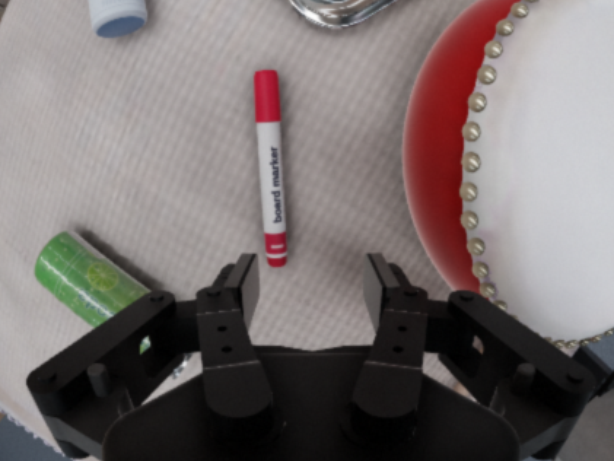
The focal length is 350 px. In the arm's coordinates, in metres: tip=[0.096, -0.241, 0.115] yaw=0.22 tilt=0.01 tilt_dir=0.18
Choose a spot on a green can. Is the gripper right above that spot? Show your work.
Green can: at (98, 292)
Where the gripper would land: (309, 211)
Offset right in the picture: about -0.160 m
Offset up in the picture: about -0.052 m
Picture right, in the arm's axes = (cos(yaw), sin(yaw)) = (cos(0.22), sin(0.22)) = (0.976, 0.218)
Picture up, in the arm's axes = (-sin(yaw), cos(yaw)) = (-0.218, 0.976)
Move = offset right * picture right + offset up * picture up = -0.160 * (0.976, 0.218) + (-0.052) * (-0.218, 0.976) = (-0.145, -0.086) m
New position = tip + move = (0.096, -0.241) + (-0.145, -0.086) = (-0.049, -0.327) m
Distance to move = sqrt((-0.145)^2 + (-0.086)^2) = 0.169 m
Lined up (within 0.02 m)? 0.169 >= 0.02, so no
